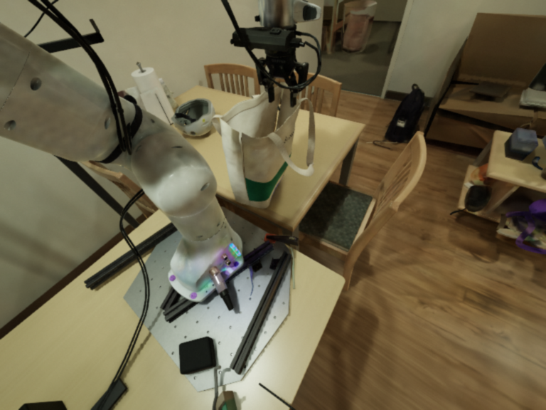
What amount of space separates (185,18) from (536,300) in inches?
109.17

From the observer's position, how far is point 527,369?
1.08 metres

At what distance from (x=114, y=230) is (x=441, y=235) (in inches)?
94.28

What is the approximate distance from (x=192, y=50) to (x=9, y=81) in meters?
1.78

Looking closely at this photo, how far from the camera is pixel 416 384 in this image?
108.1 cm

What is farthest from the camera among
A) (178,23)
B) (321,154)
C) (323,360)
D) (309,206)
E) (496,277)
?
(178,23)

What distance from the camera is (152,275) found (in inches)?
25.84

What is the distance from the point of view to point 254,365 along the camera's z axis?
0.51 metres

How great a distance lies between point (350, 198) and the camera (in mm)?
1273

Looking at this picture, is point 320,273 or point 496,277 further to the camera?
point 496,277

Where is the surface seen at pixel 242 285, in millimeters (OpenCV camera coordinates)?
(-85, 221, 611)

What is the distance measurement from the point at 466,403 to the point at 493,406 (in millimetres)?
110

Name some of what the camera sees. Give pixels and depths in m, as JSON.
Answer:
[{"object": "wooden chair", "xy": [332, 211], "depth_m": 1.232}, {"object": "black box", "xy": [195, 349], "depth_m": 0.497}, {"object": "carrier bag", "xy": [251, 123], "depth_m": 0.793}, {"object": "bike helmet", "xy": [202, 109], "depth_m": 1.289}]

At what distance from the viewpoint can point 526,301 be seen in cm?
125.6

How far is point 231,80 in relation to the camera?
169.5 centimetres

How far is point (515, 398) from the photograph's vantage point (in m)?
1.02

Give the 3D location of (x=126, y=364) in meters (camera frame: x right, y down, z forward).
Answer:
(-0.351, 0.383, 0.532)

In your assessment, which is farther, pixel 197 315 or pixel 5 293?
pixel 5 293
